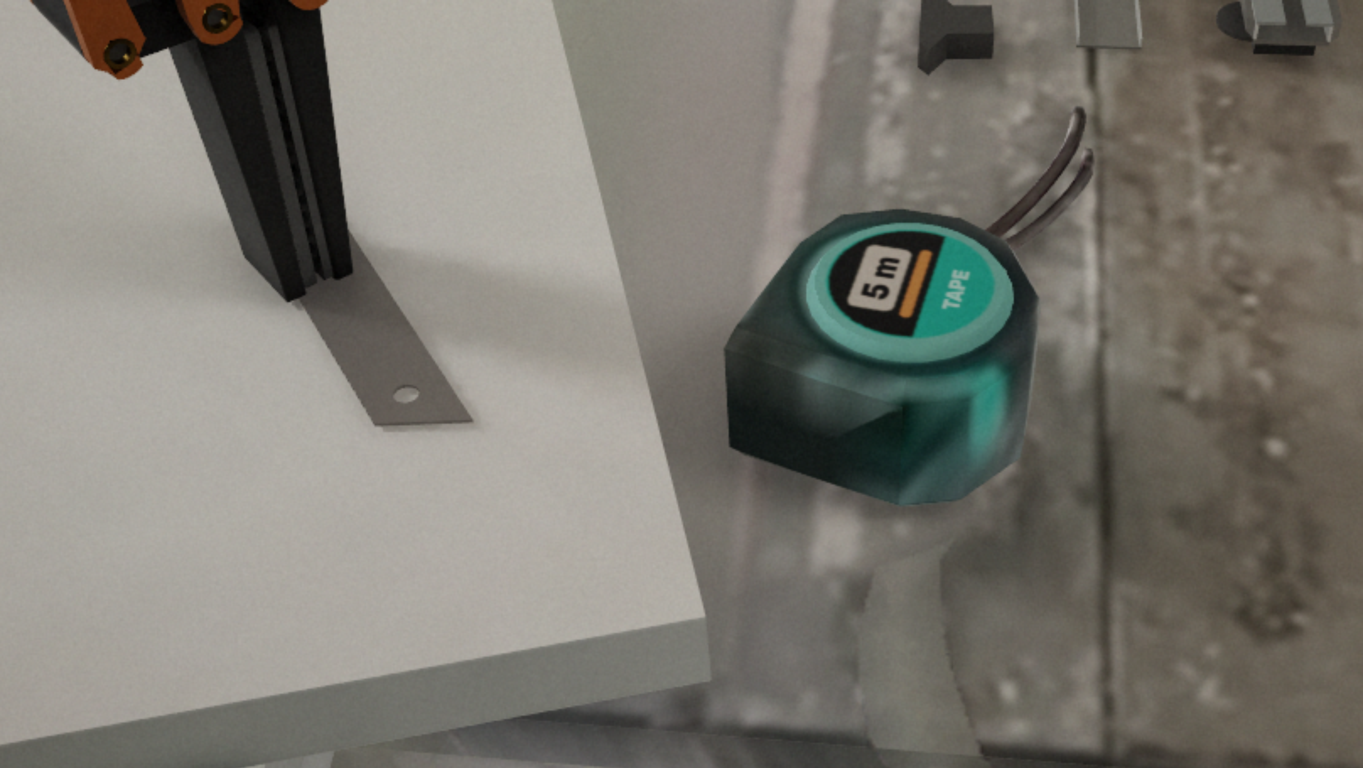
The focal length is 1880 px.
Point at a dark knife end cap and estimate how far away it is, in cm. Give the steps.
Position in the image: (945, 21)
Edge pixels: (919, 37), (993, 37)
Size in the image = 993 - 919 = 74 px
Actual size: about 2.2 cm
Distance = focal length * actual size / size in the image = 1880 * 2.2 / 74 = 55.9 cm
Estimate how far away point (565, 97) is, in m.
0.457
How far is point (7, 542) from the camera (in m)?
0.356
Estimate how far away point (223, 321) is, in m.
0.400
